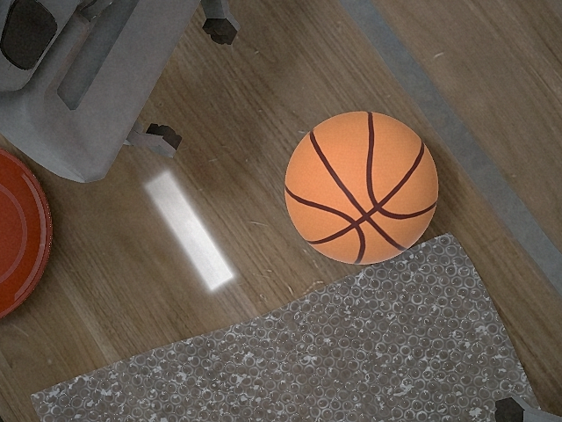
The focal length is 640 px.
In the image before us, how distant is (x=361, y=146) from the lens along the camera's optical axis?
437mm

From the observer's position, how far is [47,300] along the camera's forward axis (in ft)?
1.870

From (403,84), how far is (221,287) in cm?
23.5

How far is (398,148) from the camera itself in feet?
1.444

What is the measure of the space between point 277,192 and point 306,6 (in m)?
0.167

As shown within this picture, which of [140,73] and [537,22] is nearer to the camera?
[140,73]

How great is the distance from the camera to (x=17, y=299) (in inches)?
21.71

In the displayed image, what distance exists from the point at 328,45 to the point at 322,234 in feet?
0.632

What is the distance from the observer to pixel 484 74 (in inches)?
21.29

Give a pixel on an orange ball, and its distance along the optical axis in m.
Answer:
(380,199), 0.431 m

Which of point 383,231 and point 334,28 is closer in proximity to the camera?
point 383,231

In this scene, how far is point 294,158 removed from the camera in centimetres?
47.0

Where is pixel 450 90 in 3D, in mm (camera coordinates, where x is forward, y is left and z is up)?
(543, -146, 104)

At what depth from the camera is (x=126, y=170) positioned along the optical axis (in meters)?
0.570

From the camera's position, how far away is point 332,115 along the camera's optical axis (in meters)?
0.553

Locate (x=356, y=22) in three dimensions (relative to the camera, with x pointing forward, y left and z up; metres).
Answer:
(0.556, -0.067, 0.165)

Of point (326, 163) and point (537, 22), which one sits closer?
point (326, 163)

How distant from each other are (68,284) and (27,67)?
0.302 metres
